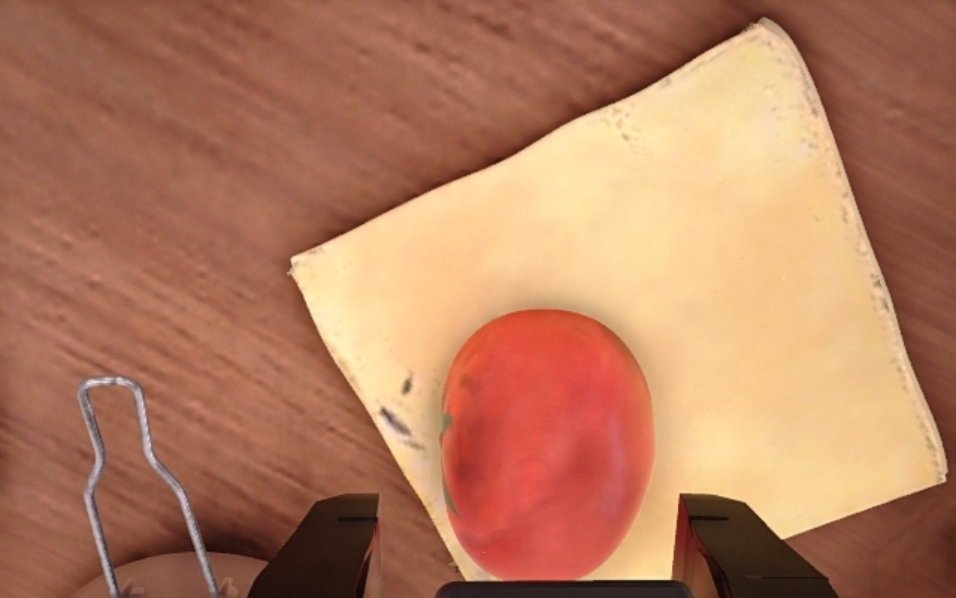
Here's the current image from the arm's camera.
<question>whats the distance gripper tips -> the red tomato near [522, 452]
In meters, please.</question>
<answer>0.015 meters.</answer>
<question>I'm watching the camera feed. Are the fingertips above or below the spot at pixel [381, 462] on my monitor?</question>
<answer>The fingertips appear below the spot at pixel [381, 462] in the camera image.</answer>
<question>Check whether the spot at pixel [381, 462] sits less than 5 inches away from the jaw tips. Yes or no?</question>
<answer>Yes.</answer>
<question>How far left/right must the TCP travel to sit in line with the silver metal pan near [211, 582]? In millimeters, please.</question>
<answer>It's 62 millimeters to the left.</answer>
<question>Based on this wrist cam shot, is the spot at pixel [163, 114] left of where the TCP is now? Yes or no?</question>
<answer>Yes.</answer>
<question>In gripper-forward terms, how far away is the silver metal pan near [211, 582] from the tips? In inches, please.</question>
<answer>Roughly 0.6 inches.</answer>
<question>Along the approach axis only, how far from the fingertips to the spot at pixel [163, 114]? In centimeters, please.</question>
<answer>Estimated 4.1 centimeters.</answer>
